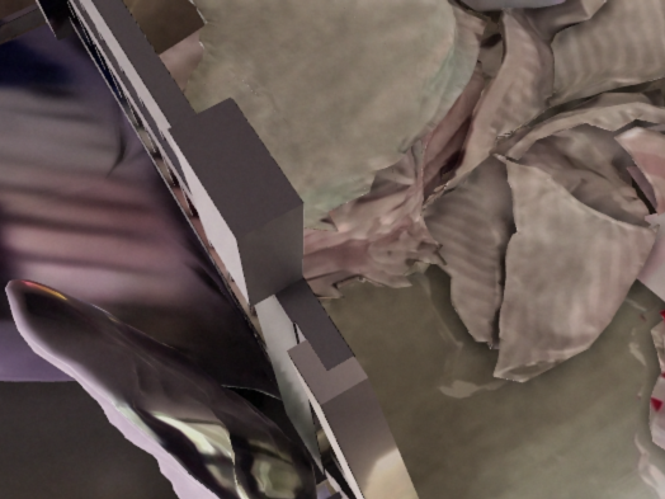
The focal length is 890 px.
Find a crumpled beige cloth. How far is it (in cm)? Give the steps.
Location: (546, 235)
Edge pixels: (550, 118), (637, 276)
Size in pixels = sqrt((637 - 550)**2 + (276 - 118)**2) = 180 px
True size ~ 12.5 cm
Distance = focal length * true size / size in pixels = 890 * 12.5 / 180 = 61.8 cm
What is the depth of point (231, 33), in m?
0.55
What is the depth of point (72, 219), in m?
0.43
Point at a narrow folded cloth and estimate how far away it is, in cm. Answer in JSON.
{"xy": [523, 89], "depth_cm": 62.1}
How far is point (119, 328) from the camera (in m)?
0.37
